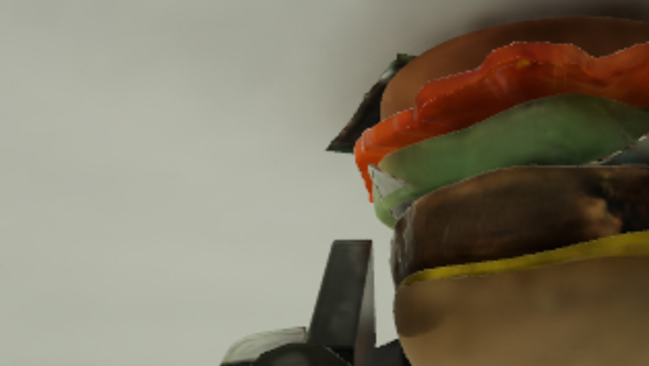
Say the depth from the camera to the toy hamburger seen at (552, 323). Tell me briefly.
Somewhere near 129 millimeters.
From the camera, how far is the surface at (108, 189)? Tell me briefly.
237 millimeters from the camera.
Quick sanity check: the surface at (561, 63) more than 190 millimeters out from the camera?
No.
